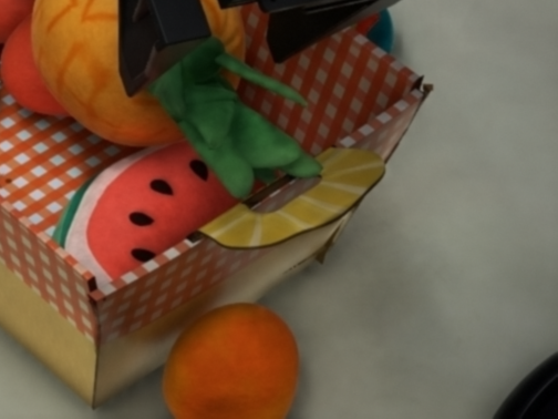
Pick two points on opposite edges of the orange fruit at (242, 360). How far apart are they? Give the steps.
Real size: about 5.3 cm
Edge pixels: (167, 360), (298, 360)
Apparent size = 298 - 167 = 131 px
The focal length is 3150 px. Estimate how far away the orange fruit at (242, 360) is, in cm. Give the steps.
Depth = focal length * real size / apparent size = 3150 * 5.3 / 131 = 127.4 cm
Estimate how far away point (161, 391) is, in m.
1.292
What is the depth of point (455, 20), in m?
1.467
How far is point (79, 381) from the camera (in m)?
1.276
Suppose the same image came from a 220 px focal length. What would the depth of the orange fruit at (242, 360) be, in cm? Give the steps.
Depth = focal length * real size / apparent size = 220 * 5.3 / 131 = 8.9 cm
